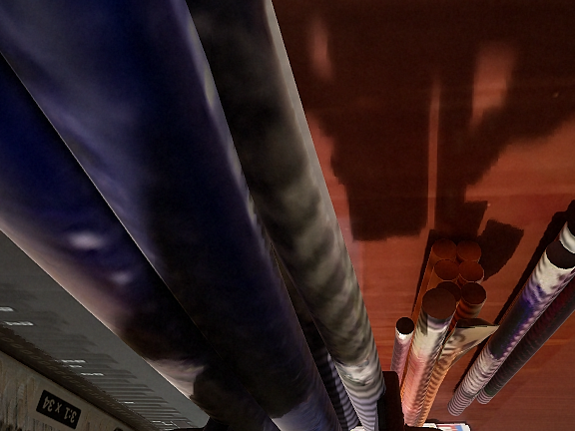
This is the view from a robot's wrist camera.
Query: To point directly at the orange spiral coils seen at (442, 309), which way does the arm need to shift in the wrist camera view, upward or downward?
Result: Up.
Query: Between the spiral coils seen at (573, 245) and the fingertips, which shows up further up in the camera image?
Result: The spiral coils seen at (573, 245).
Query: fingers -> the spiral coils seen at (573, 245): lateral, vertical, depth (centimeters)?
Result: 9.8 centimeters right, 3.9 centimeters up and 4.9 centimeters forward.
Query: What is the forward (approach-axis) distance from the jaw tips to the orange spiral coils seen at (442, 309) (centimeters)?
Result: ~3.1 centimeters.
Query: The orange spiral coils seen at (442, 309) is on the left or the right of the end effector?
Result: Right.
